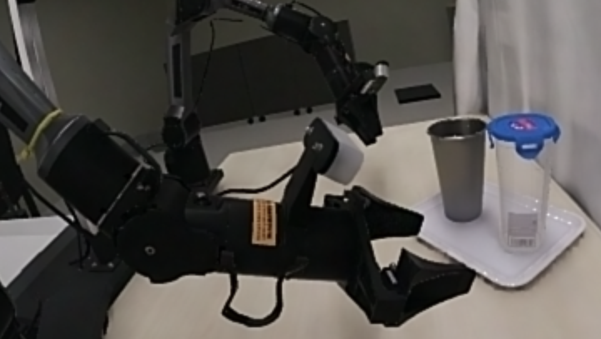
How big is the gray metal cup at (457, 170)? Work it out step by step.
True size ≈ 16.1 cm
Edges: (457, 117), (457, 221)
Size in the image = 221 − 117 = 104 px
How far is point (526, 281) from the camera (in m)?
0.392
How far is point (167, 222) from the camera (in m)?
0.218
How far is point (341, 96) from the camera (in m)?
0.638
